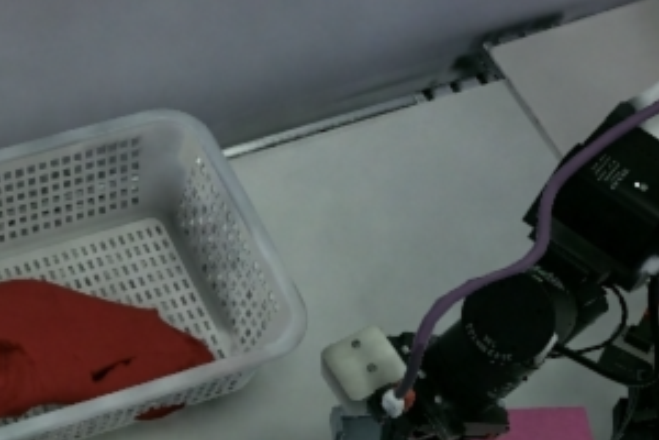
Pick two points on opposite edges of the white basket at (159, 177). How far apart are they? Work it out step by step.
Physical size: about 25.5 cm
Edges: (17, 145), (107, 430)
Size in the image = sqrt((107 - 17)^2 + (430 - 145)^2) = 299 px
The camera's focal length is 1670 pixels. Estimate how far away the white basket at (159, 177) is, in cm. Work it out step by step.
Distance from the camera = focal length * physical size / size in the image = 1670 * 25.5 / 299 = 142.4 cm
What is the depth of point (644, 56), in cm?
164.3
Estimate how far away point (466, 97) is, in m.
1.60
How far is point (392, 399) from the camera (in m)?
0.99
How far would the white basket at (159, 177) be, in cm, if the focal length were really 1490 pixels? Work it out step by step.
Distance from the camera = focal length * physical size / size in the image = 1490 * 25.5 / 299 = 127.1 cm
